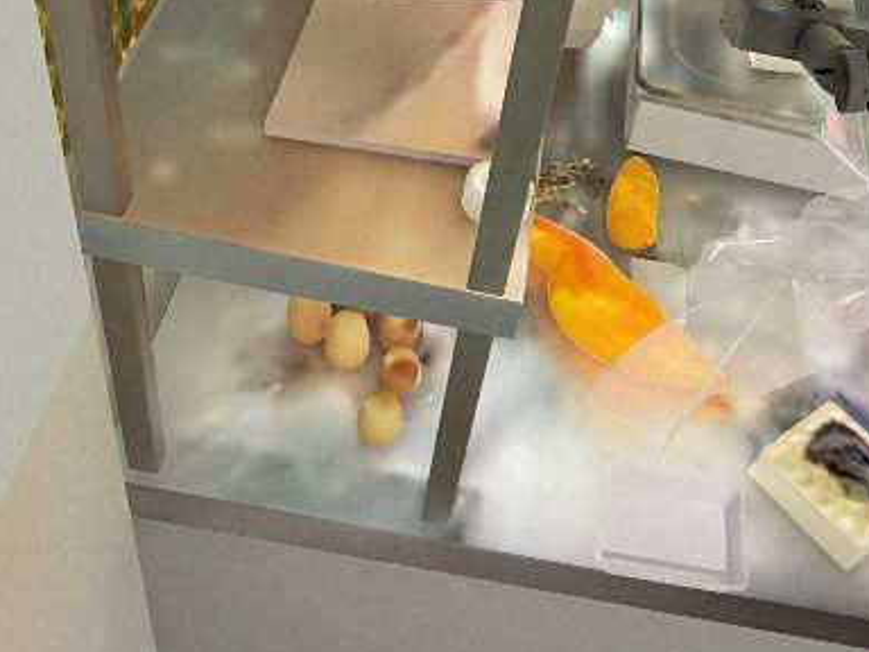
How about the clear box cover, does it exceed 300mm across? no
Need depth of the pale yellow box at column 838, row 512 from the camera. 995mm
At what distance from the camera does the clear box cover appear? 976mm
